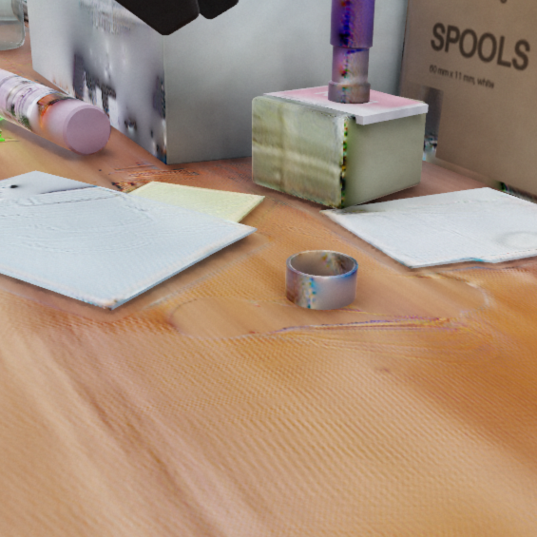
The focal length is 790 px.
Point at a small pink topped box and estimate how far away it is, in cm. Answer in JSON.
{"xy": [373, 160], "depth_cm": 39.1}
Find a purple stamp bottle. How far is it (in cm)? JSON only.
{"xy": [354, 55], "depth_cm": 38.7}
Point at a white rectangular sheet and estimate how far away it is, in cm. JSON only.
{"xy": [85, 234], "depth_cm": 32.5}
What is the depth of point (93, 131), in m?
0.44
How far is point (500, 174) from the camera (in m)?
0.44
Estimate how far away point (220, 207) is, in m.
0.37
